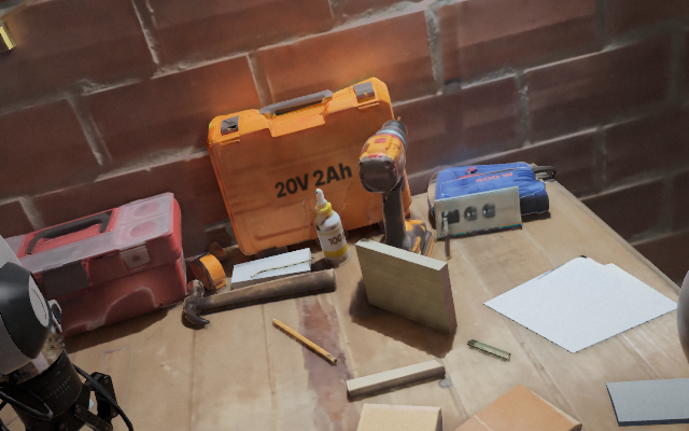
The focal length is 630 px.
1. Next, the distance between the blue jigsaw located at (464, 211) and the orange cordless drill located at (384, 151).
[a] 23.6 centimeters
[b] 48.4 centimeters
[a]
2. Not the pixel distance, the real one: how far is the white sheets located at (596, 293) from the spot at pixel (301, 369)?
[a] 22.0 centimeters
[b] 42.7 centimeters
[c] 11.3 centimeters
[d] 5.8 centimeters
[b]
3. What is the distance between the camera and the blue jigsaw located at (464, 211)?
[a] 176.5 centimeters
[b] 481.0 centimeters
[c] 291.3 centimeters
[d] 106.9 centimeters
[d]
4. Depth of the orange cordless drill located at (384, 151) minus depth of the grey sandpaper located at (672, 393)?
[a] 31.0 centimeters
[b] 48.6 centimeters
[c] 19.8 centimeters
[c]
5. Can you tell how far the small wooden strip located at (385, 381) is from the camera?
[a] 81.1 centimeters
[b] 134.7 centimeters
[c] 48.9 centimeters
[d] 29.4 centimeters
[a]
